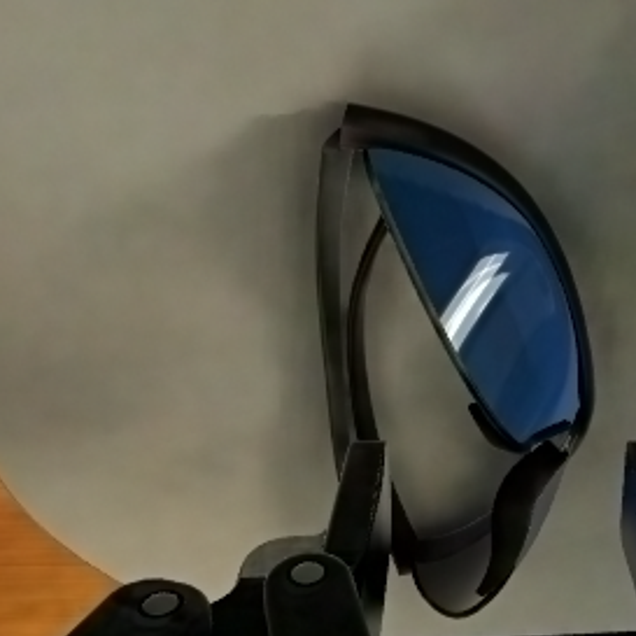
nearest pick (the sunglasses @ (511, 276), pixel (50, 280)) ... the sunglasses @ (511, 276)
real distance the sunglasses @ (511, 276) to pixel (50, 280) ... 9.9 centimetres
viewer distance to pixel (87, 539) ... 26.5 centimetres
